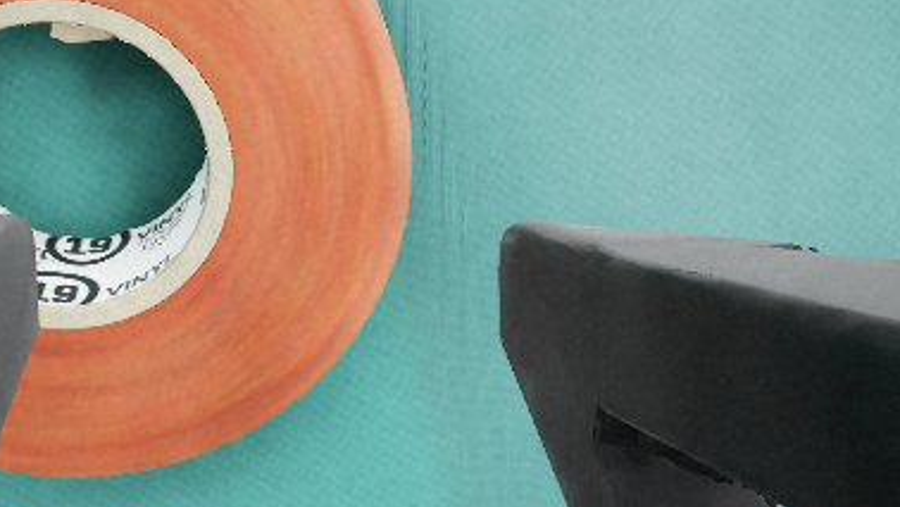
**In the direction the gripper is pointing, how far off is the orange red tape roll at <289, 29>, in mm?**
About 30 mm.

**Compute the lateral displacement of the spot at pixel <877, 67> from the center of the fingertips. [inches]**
Right by 3.2 in.

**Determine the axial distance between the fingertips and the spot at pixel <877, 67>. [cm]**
About 6.8 cm.

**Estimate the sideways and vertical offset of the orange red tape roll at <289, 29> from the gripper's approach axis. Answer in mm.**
Right by 2 mm, then up by 15 mm.

